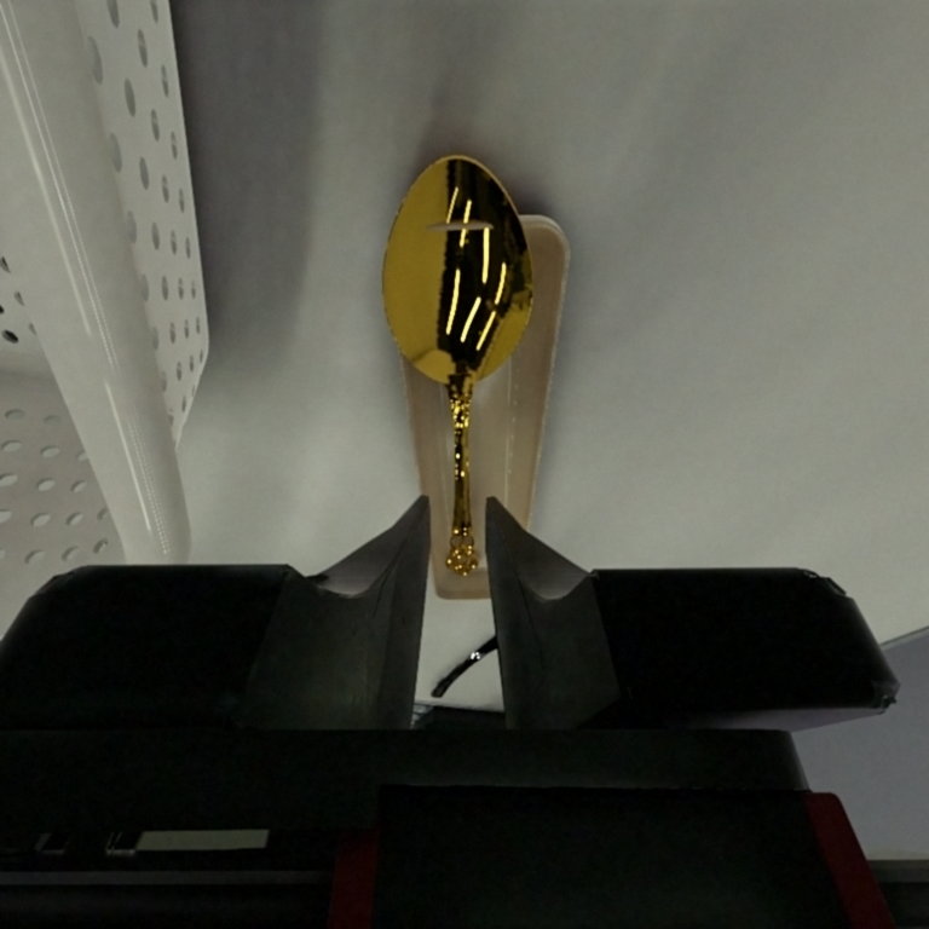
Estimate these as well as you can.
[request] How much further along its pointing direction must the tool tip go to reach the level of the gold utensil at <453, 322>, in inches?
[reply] 1.4 in.
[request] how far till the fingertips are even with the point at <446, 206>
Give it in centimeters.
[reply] Still 3.3 cm.
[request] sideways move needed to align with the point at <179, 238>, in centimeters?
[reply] 6.5 cm left, more or less.
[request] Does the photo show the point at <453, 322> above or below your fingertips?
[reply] In the photo, the point at <453, 322> is above the fingertips.
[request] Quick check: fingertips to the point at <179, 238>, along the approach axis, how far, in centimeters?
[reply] That'd be 2.2 cm.
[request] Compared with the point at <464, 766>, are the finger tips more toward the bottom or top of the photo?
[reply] The finger tips are nearer the top of the photo than the point at <464, 766>.
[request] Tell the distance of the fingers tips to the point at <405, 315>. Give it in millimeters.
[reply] Estimated at 58 mm.
